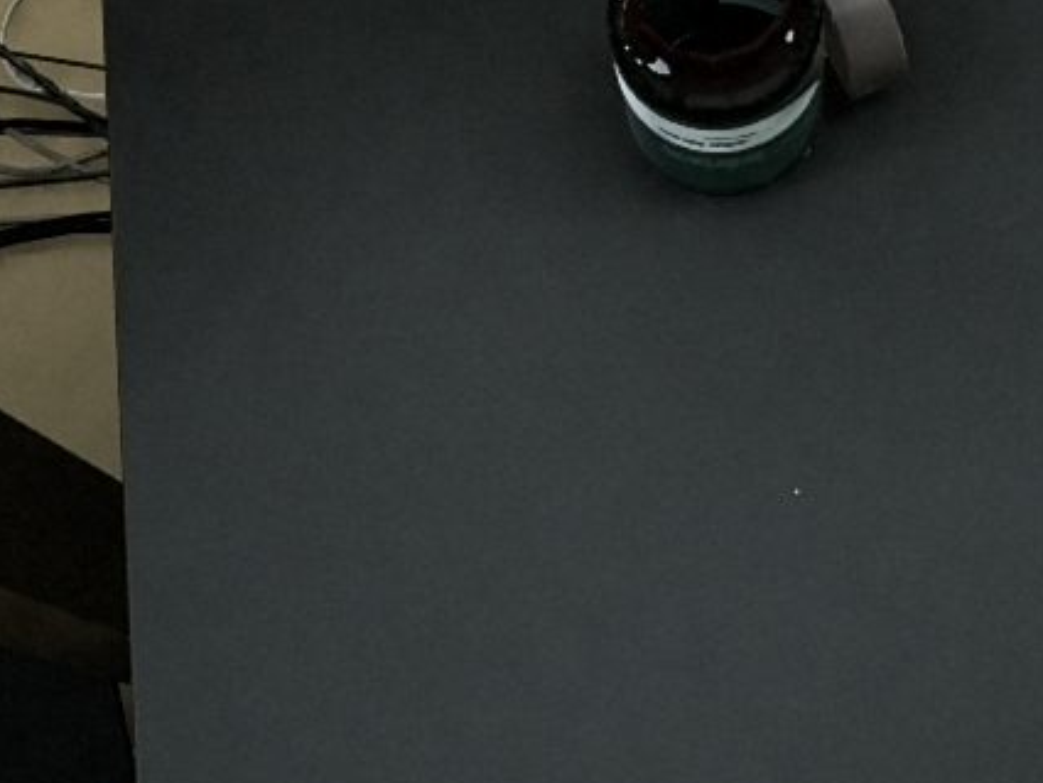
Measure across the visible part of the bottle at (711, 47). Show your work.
True size ≈ 6.2 cm
Edges: (611, 47), (824, 47)
Apparent size = 824 − 611 = 213 px
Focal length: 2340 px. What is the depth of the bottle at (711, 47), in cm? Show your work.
Depth = focal length × true size ÷ apparent size = 2340 × 6.2 ÷ 213 = 68.1 cm
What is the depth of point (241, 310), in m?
0.760
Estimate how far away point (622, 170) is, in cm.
76.5
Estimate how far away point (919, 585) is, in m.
0.735
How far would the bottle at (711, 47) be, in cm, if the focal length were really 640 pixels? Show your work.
Depth = focal length × true size ÷ apparent size = 640 × 6.2 ÷ 213 = 18.6 cm
